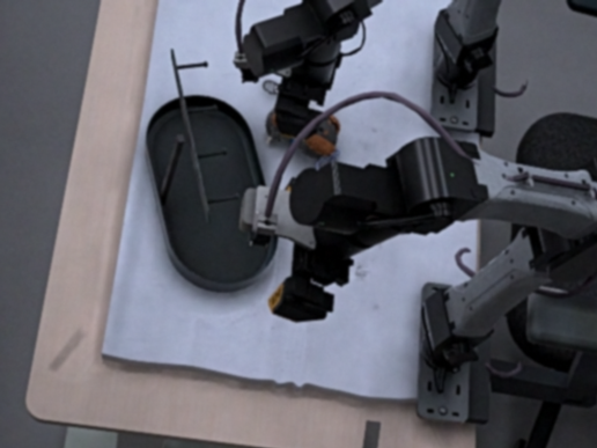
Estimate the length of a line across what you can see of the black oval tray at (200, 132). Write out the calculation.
True size: about 16.1 cm
Edges: (151, 182), (258, 157)
Apparent size = sqrt((258 - 151)^2 + (182 - 157)^2) = 110 px
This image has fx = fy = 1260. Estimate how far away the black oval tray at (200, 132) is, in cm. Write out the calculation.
Distance from the camera = focal length * true size / apparent size = 1260 * 16.1 / 110 = 184.4 cm
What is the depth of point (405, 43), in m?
1.950
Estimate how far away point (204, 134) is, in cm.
180.2
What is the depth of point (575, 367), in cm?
191.8
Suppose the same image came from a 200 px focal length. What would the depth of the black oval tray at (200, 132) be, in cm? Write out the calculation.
Distance from the camera = focal length * true size / apparent size = 200 * 16.1 / 110 = 29.3 cm
